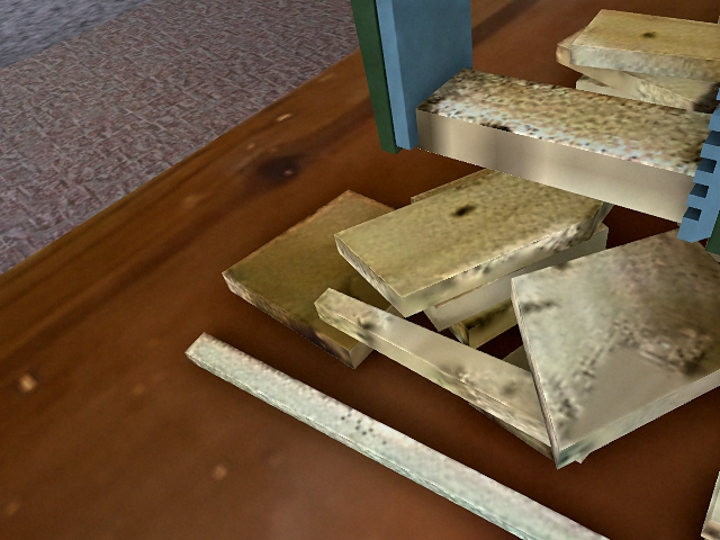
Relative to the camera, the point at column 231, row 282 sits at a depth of 165 millimeters.
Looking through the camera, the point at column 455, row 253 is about 130 millimeters away.
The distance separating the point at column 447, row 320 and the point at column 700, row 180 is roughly 66 millimeters.
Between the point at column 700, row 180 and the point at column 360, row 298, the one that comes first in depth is the point at column 700, row 180.
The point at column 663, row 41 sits 180 millimeters from the camera.
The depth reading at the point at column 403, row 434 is 125 millimeters.
